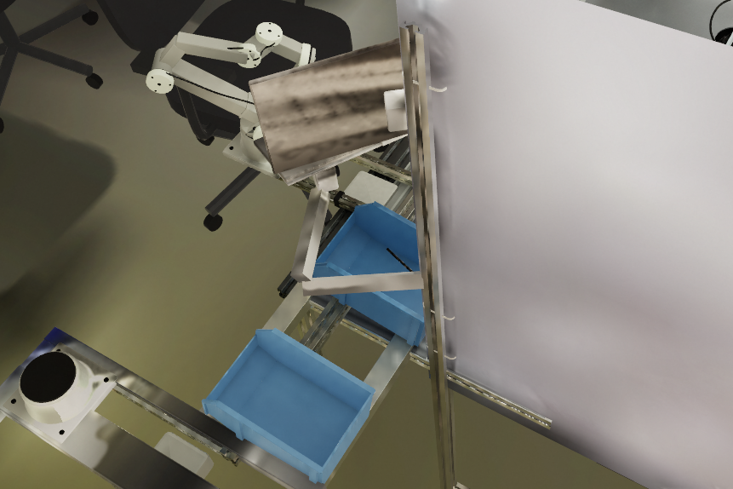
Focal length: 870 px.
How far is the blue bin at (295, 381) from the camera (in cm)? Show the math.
Actual size ~ 24.0 cm
Edge pixels: (230, 366), (351, 441)
Size in pixels = sqrt((351 - 230)**2 + (441 - 366)**2) = 142 px
Distance = focal length * actual size / size in pixels = 870 * 24.0 / 142 = 147.0 cm
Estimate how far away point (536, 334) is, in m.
1.26
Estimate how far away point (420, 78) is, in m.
0.94
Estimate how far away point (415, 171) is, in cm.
108.5
